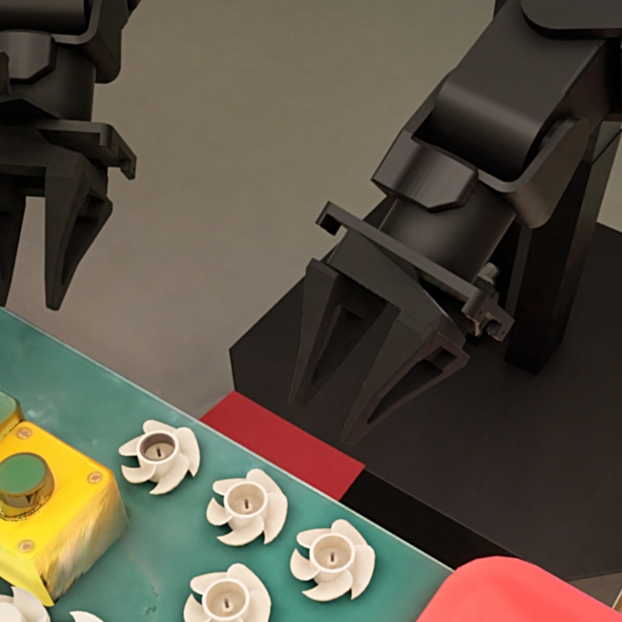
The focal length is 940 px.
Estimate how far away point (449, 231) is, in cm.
46.3
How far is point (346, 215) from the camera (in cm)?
47.7
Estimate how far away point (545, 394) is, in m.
1.27
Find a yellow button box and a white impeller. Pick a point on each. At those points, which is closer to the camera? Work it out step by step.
Yellow button box: at (69, 507), depth ≈ 49.2 cm
White impeller: at (181, 458), depth ≈ 55.3 cm
Compare the depths: 49.2 < 55.3
Closer: yellow button box
